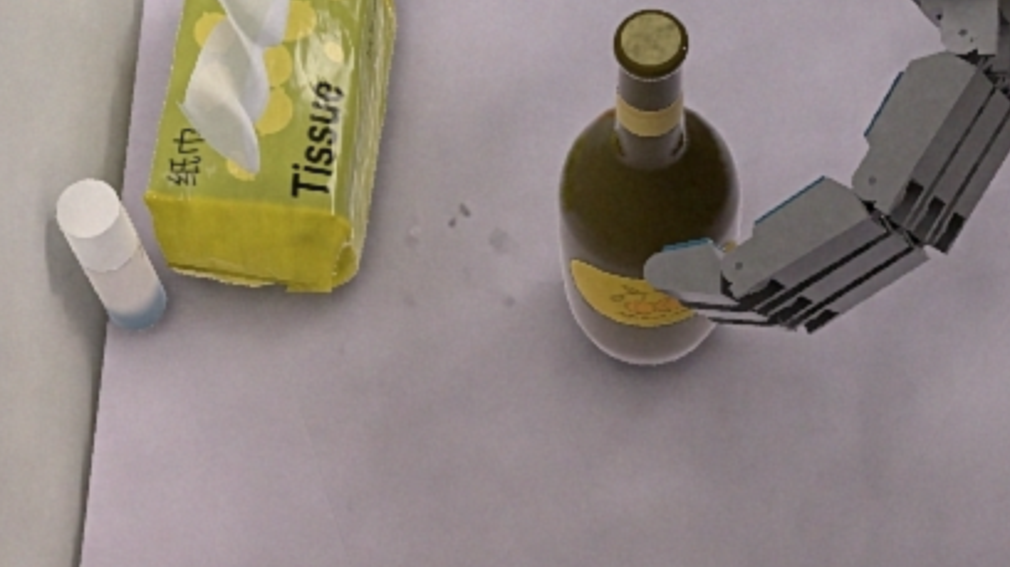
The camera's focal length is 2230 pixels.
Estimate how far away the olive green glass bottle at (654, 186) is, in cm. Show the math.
Actual size ≈ 8.1 cm
Opposite edges: (556, 186), (739, 186)
Size in the image = 739 − 556 = 183 px
Distance = focal length × actual size ÷ size in the image = 2230 × 8.1 ÷ 183 = 98.7 cm
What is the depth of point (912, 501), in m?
1.09
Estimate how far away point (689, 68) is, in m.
1.19
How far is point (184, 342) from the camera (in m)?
1.18
